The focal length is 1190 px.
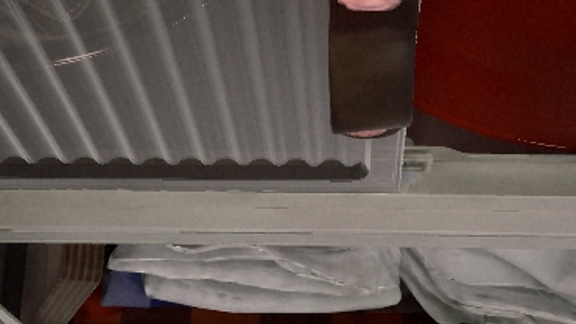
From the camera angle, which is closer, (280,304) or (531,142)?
(531,142)

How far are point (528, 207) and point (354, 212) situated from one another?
6.0cm

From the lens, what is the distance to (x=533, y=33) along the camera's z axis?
445mm

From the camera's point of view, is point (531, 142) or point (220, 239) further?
point (220, 239)

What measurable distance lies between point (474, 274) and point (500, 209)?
24.0 cm

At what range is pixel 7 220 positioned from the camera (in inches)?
17.12

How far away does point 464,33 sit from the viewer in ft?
1.461

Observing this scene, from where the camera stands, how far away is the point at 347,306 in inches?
25.78

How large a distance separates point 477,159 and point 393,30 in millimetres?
133

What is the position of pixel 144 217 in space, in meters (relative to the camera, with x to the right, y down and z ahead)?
(-0.051, 0.020, 0.427)

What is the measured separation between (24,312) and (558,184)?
380mm

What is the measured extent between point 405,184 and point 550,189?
0.049 meters

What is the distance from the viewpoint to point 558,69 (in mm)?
435

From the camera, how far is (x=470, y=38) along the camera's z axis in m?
0.444

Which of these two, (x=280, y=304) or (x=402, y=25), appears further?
(x=280, y=304)

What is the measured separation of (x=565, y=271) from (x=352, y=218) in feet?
0.814

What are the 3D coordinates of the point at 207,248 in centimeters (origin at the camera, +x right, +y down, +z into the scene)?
(-4.2, 4.6, 63.1)

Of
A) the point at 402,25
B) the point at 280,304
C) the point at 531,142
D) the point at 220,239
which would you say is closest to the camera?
the point at 402,25

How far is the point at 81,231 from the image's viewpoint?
1.460 feet

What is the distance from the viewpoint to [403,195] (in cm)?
39.7

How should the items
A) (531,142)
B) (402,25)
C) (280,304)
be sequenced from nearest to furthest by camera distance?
(402,25) < (531,142) < (280,304)

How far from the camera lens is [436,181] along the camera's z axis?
0.397 m

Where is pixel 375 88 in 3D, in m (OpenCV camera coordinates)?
(0.021, -0.018, 0.286)
